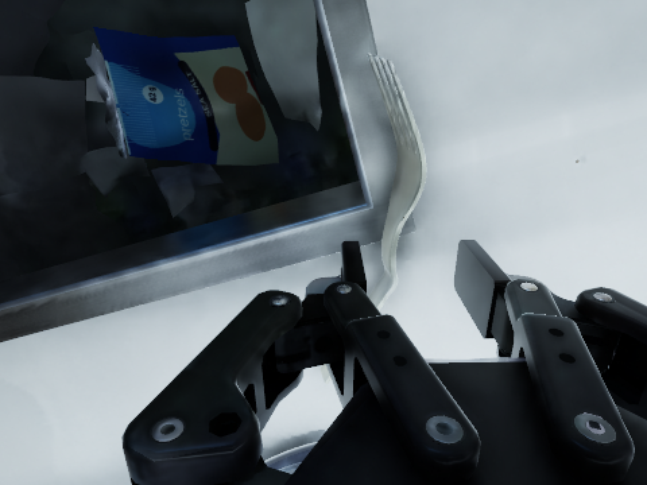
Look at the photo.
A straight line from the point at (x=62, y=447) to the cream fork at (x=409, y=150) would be 9.6 inches long.
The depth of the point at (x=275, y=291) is 4.7 inches.
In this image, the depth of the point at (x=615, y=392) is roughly 4.4 inches.
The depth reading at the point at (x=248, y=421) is 3.0 inches.
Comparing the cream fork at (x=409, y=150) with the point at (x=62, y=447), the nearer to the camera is the cream fork at (x=409, y=150).
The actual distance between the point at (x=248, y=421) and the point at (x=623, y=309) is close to 3.9 inches.
